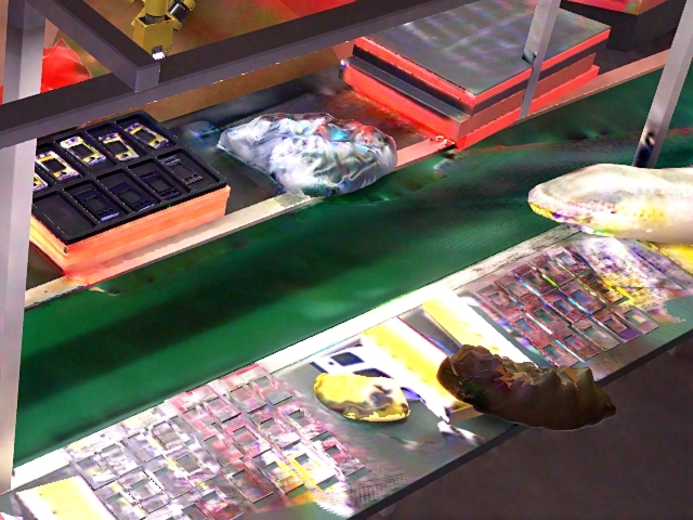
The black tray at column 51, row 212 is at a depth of 3.6 m.
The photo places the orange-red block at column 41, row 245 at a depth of 3.6 m.
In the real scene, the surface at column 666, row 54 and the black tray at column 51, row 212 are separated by 2.1 m, point to point.
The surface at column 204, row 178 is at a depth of 3.8 m.
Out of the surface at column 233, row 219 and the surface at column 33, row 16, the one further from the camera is the surface at column 233, row 219.
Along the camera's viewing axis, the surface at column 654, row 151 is 4.1 m out.
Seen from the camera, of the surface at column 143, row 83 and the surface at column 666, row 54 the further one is the surface at column 666, row 54.
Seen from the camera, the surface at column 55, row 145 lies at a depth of 3.8 m.
